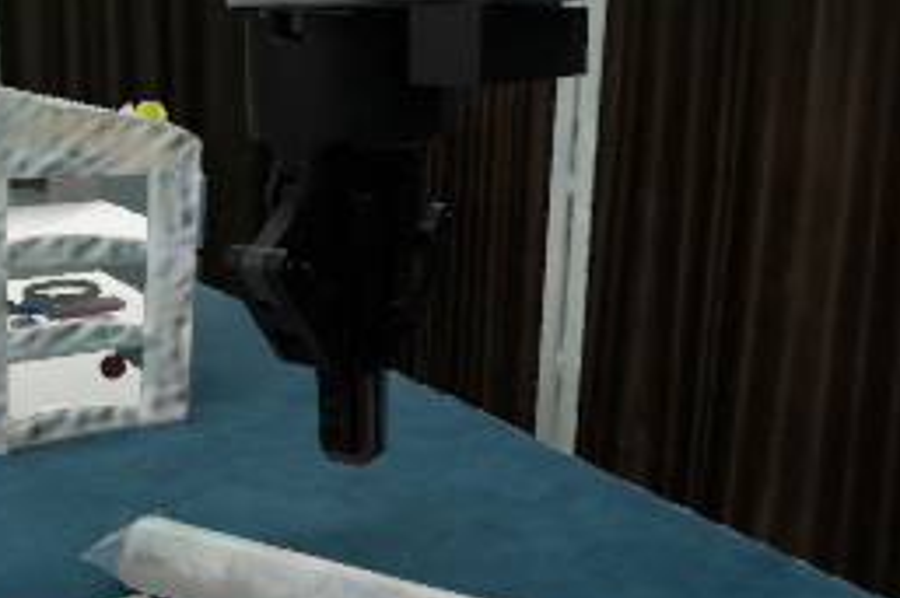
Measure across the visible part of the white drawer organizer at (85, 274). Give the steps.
Actual span ≈ 23.3 cm
Edges: (57, 97), (57, 439)
Span in the image = 439 - 97 = 342 px
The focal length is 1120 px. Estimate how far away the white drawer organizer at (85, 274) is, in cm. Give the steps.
Distance = focal length * actual span / span in the image = 1120 * 23.3 / 342 = 76.3 cm
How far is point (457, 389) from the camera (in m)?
1.331
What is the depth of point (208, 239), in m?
1.484
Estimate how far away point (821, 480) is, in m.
0.959
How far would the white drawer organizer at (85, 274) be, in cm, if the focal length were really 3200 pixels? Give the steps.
Distance = focal length * actual span / span in the image = 3200 * 23.3 / 342 = 218.0 cm
